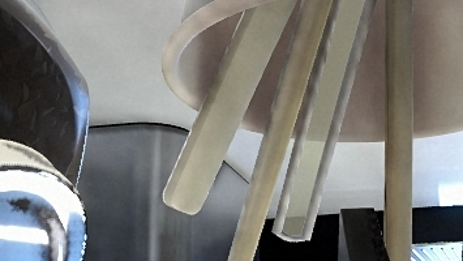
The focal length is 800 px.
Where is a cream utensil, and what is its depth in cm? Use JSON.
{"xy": [312, 131], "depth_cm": 20.7}
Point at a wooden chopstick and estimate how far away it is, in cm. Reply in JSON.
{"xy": [401, 154], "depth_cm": 20.7}
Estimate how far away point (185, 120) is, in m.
0.552
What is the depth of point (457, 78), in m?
0.204
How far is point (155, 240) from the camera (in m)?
0.531
